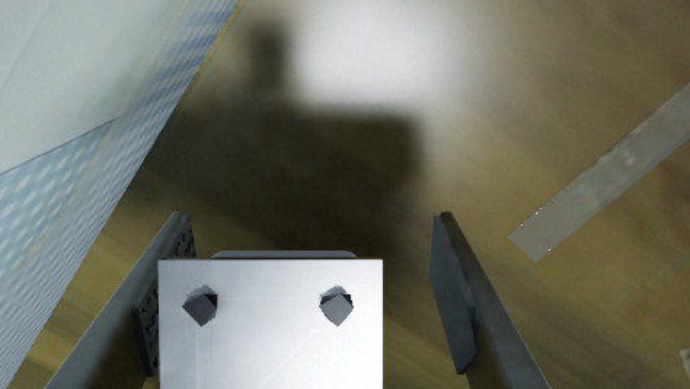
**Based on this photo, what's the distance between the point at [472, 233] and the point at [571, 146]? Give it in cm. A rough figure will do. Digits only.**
8

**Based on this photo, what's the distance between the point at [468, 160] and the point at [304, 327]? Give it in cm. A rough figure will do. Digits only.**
24

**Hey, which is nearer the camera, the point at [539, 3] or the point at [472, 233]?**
point at [539, 3]

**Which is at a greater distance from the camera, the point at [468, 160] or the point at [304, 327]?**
point at [468, 160]

